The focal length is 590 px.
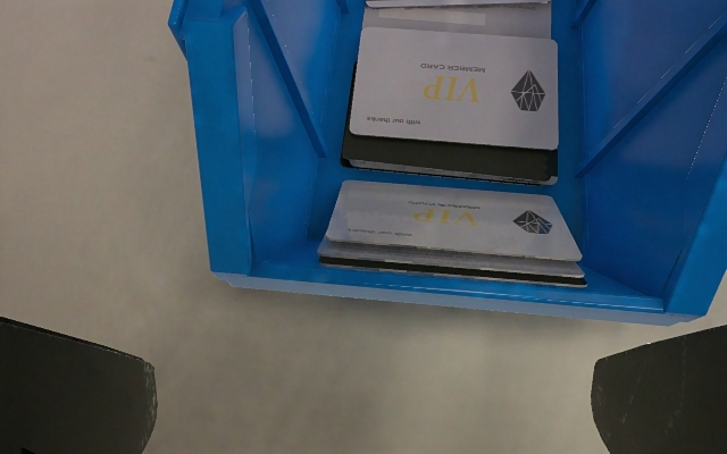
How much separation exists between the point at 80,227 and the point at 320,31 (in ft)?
0.425

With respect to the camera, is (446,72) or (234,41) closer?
(234,41)

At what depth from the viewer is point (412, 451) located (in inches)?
8.39

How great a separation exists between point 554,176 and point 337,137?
0.092 m

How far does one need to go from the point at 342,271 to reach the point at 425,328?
62 millimetres

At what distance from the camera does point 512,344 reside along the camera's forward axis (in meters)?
0.225

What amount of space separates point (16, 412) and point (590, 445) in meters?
0.196

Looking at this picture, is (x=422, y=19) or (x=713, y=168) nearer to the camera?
(x=713, y=168)

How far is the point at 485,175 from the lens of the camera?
238 millimetres

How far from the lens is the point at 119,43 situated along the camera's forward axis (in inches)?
10.92

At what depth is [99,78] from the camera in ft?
0.889

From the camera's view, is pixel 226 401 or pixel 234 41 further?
pixel 226 401

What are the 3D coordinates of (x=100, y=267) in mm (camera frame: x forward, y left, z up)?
(240, 107, -16)

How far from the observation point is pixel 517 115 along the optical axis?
244 mm

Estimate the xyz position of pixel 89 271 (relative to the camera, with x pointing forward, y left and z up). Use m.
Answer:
(0.239, 0.112, -0.018)

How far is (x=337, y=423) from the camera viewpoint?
217mm

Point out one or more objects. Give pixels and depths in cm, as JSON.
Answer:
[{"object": "white card", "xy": [361, 208], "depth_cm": 22.0}]

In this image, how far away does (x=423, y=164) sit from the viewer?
240 mm
